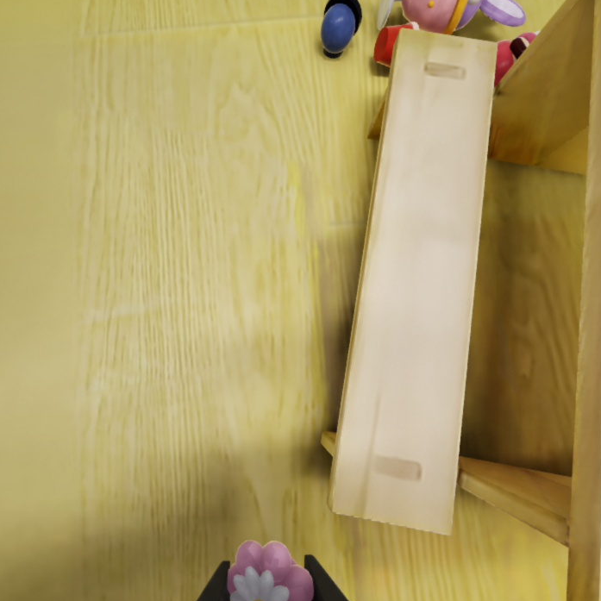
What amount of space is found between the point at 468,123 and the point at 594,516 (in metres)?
0.201

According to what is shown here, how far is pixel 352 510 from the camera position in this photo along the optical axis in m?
0.127

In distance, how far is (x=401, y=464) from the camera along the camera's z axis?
0.138 m

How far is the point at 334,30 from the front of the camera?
0.828 ft

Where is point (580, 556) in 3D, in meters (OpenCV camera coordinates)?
(0.087, 0.085, 0.091)

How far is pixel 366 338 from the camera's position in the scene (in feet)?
0.508

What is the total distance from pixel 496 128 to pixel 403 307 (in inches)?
6.28

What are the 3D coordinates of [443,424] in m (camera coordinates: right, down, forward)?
(0.070, 0.070, 0.148)

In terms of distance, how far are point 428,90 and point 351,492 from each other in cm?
23.7

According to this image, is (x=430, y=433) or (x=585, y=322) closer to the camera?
(x=585, y=322)

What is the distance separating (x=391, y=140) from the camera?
0.635ft

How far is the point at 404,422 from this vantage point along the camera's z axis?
145 millimetres

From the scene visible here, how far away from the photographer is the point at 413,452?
141mm

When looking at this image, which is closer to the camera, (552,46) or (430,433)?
(430,433)

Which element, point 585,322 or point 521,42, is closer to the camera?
point 585,322

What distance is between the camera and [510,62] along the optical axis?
24.9cm

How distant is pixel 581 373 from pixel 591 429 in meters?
0.019
